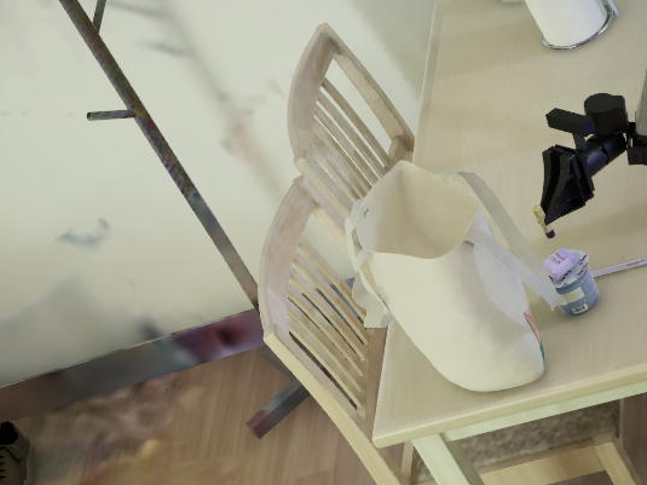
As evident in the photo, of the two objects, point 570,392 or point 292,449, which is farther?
point 292,449

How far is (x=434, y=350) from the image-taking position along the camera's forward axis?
396.8 centimetres

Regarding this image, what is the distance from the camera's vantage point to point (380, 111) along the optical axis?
5109 mm

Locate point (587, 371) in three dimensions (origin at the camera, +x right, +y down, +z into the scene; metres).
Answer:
(0.443, 0.218, 3.956)

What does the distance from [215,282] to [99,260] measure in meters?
0.283

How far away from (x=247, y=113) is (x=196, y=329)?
0.679m

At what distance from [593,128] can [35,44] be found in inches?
66.15

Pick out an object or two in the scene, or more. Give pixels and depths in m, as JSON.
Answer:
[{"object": "paper towel roll", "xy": [562, 11], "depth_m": 4.638}, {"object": "chair", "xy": [311, 59], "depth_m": 4.933}, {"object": "white bag", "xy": [409, 263], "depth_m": 3.833}]

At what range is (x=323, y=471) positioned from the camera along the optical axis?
5.306 metres

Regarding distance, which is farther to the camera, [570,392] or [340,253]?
[340,253]

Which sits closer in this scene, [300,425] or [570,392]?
[570,392]

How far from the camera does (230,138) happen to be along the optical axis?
5.363 m

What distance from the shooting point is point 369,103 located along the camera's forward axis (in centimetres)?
509.7

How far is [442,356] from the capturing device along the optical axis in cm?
397.0

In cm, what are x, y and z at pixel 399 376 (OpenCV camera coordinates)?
(13.5, 23.8, 417.2)

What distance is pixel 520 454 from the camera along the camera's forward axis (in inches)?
174.32

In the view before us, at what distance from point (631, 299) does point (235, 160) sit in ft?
5.155

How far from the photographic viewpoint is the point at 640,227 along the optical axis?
13.703 feet
